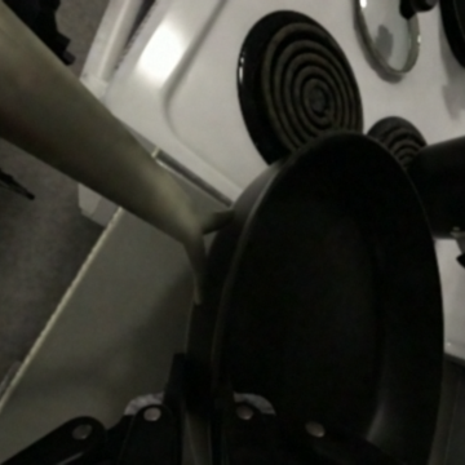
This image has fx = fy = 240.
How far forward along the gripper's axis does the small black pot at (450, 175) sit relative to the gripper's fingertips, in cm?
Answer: 16.5
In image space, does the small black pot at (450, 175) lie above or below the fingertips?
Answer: Above.
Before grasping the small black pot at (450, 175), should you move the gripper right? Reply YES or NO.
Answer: YES.
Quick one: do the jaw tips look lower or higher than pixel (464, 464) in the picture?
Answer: Higher.
